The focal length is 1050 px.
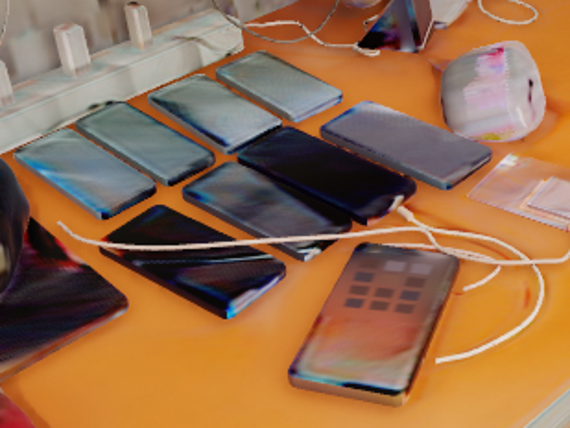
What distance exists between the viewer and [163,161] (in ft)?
3.314

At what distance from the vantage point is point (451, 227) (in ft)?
2.928

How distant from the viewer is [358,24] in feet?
4.061

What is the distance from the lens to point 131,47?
1.160 m

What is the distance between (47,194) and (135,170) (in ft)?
0.275

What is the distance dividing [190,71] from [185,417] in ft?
1.707

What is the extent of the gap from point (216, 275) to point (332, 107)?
294mm

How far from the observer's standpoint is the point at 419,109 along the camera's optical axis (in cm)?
106.1

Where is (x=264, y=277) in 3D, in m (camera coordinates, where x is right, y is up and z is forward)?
(-0.015, -0.050, 0.849)

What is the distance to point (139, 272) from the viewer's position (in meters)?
0.884

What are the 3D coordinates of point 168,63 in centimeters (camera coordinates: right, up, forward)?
(-12.5, 16.4, 115.2)

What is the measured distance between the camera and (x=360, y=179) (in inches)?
37.30

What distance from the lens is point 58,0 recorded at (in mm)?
1110

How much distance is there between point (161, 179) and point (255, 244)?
135 mm

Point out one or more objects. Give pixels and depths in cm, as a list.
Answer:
- black upright gadget (403, 24): 114.8 cm
